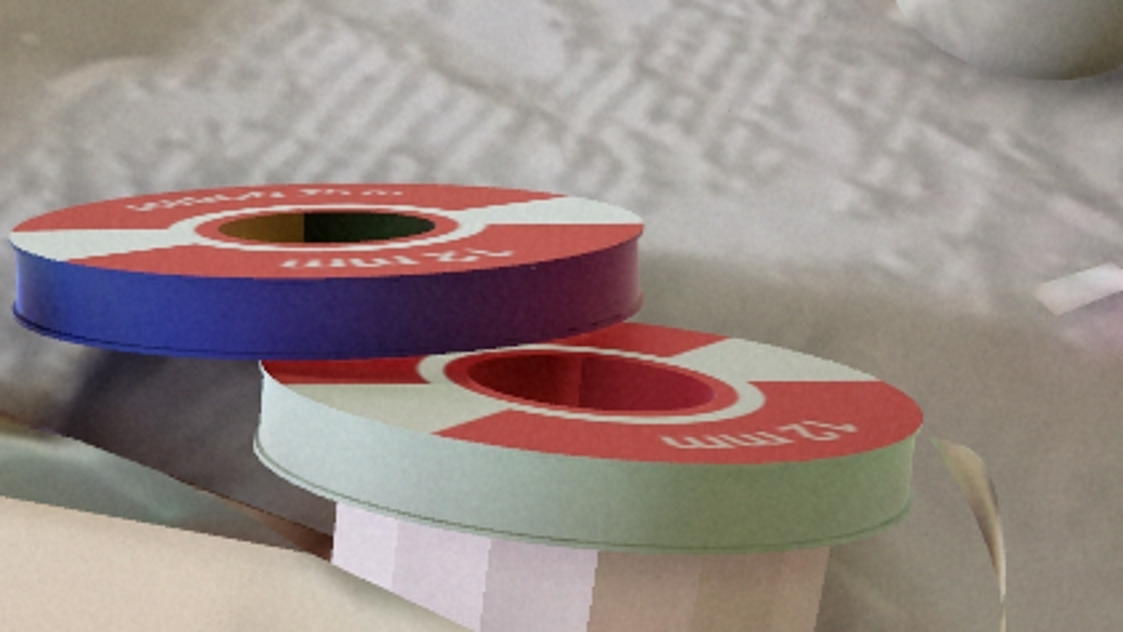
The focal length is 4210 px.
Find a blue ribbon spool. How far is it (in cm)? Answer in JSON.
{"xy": [425, 254], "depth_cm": 60.6}
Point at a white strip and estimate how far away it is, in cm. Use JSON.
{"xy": [1092, 284], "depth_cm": 68.8}
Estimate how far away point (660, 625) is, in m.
0.581
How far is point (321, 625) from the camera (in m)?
0.547
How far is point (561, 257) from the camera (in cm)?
60.2
